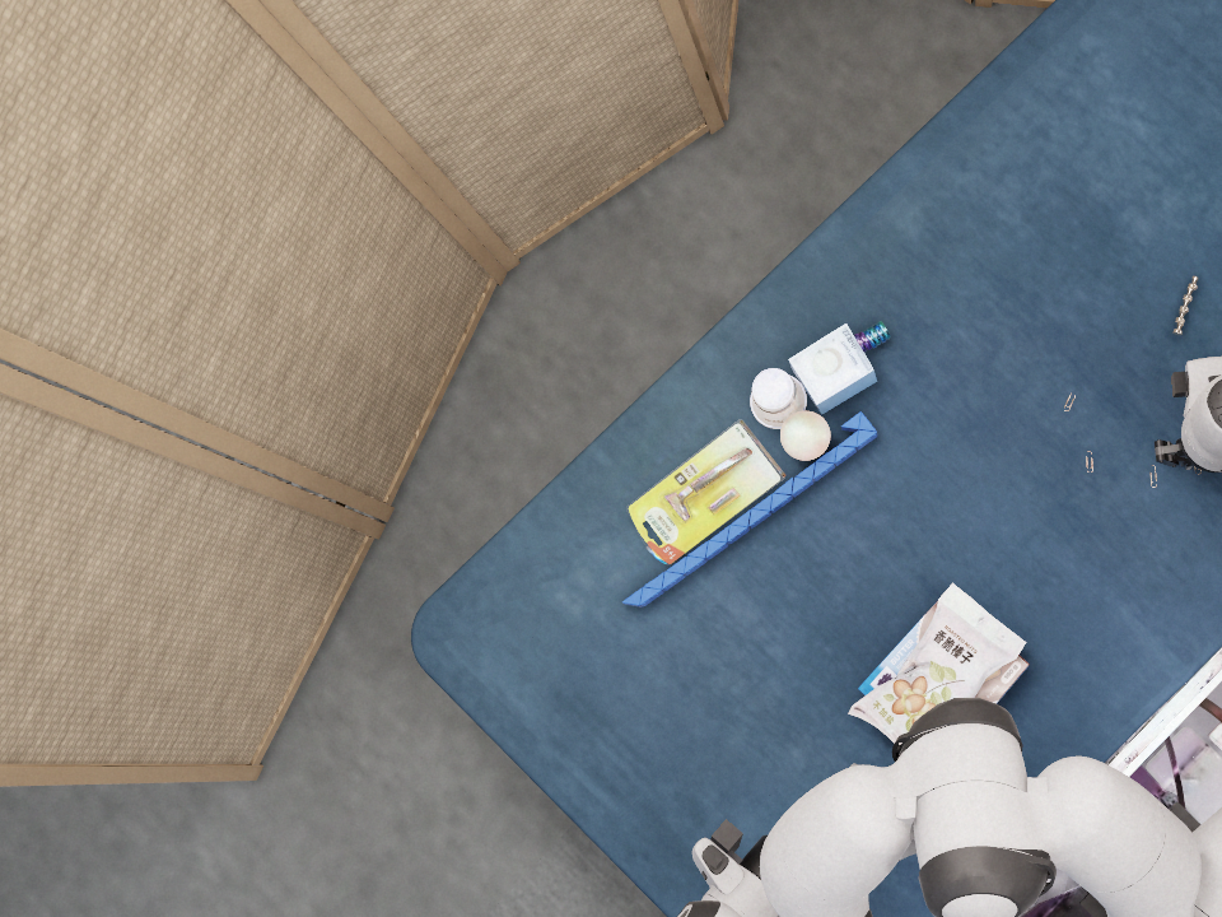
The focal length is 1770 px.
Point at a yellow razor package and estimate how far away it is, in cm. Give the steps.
Location: (744, 482)
Edge pixels: (642, 541), (763, 447)
Span in the image = √((763 - 642)² + (541 - 447)²) = 153 px
Actual span ≈ 19.6 cm
Distance = focal length × actual span / span in the image = 1770 × 19.6 / 153 = 226.7 cm
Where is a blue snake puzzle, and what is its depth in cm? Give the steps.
Location: (661, 586)
Edge pixels: (625, 604), (870, 423)
Span in the image = √((870 - 625)² + (604 - 423)²) = 305 px
Actual span ≈ 38.5 cm
Distance = focal length × actual span / span in the image = 1770 × 38.5 / 305 = 223.4 cm
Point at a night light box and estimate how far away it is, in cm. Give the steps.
Location: (819, 375)
Edge pixels: (804, 387), (863, 351)
Span in the image = √((863 - 804)² + (387 - 351)²) = 69 px
Actual span ≈ 8.6 cm
Distance = focal length × actual span / span in the image = 1770 × 8.6 / 69 = 220.6 cm
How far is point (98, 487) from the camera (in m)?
2.13
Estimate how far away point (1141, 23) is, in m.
2.32
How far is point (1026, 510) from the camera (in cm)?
222.2
